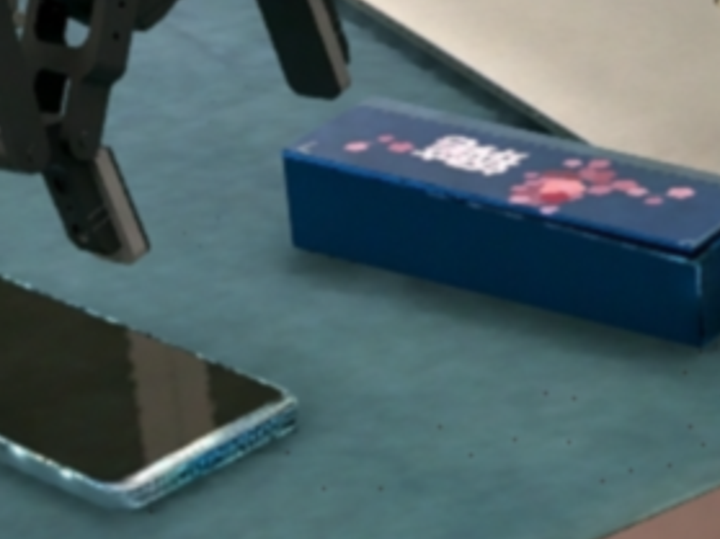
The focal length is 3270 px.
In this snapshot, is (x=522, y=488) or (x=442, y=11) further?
(x=442, y=11)

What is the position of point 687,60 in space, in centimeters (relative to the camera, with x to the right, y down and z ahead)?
(11.7, -7.5, 116.7)

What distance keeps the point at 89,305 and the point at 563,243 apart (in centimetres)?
16.2

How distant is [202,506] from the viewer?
36.50 inches

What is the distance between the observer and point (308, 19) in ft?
3.223

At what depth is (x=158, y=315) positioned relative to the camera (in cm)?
104.6

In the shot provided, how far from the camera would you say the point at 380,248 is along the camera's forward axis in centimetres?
105.5

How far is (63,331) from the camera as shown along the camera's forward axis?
1.019 meters

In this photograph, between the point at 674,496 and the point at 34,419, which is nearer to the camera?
the point at 674,496

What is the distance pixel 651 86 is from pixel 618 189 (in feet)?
0.479

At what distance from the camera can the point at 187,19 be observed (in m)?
1.295

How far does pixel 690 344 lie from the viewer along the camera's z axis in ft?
3.235

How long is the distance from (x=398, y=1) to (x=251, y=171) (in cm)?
14.0

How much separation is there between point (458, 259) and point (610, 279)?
6.0cm

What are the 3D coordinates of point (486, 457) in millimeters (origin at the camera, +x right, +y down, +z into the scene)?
(36, 54, 937)

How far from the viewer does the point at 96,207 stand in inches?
36.87

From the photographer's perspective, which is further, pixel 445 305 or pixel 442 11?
pixel 442 11
